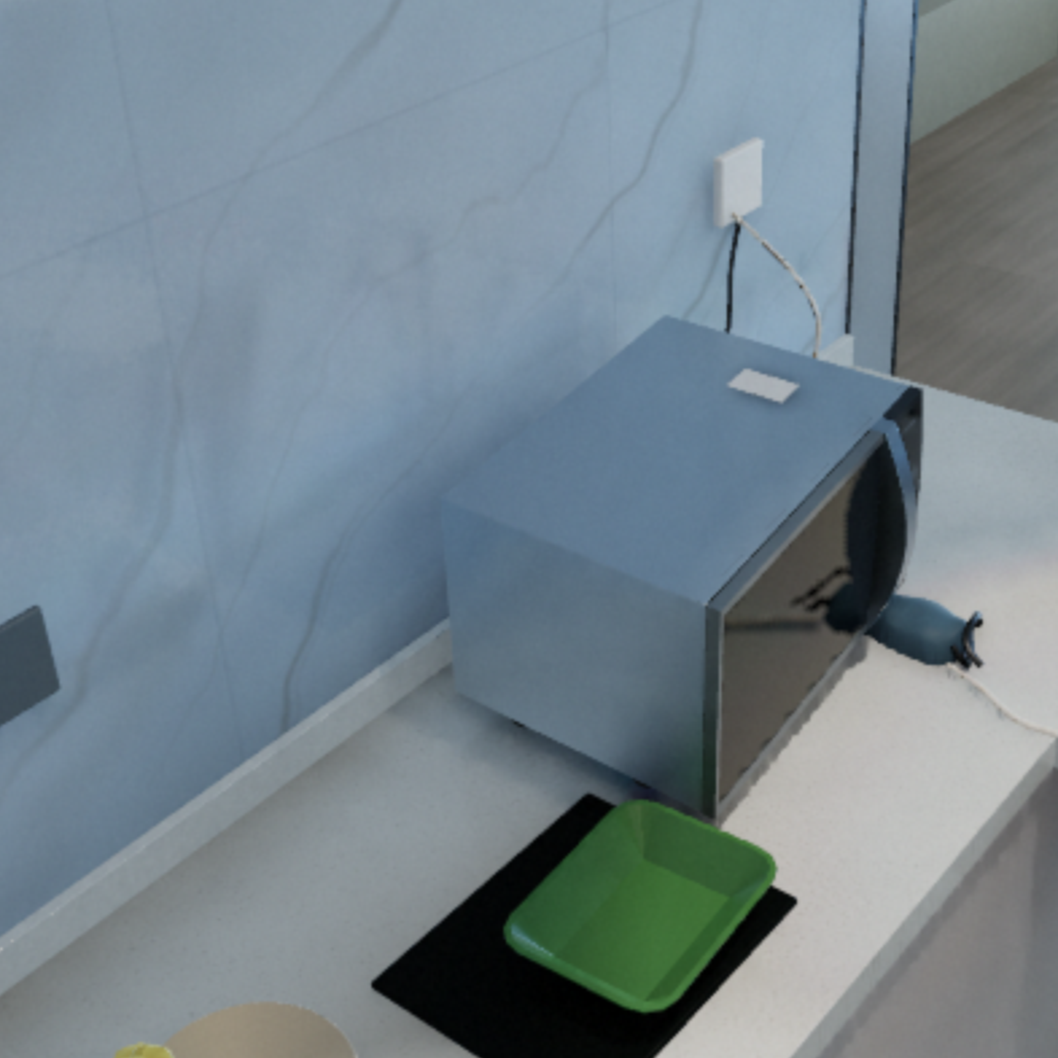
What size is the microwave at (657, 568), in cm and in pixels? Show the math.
Real size: about 47.2 cm
Opposite edges: (570, 748), (768, 345)
Size in the image = sqrt((768 - 570)^2 + (748 - 345)^2) = 449 px
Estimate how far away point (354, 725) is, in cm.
171.0
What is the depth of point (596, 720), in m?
1.57
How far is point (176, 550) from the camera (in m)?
1.47
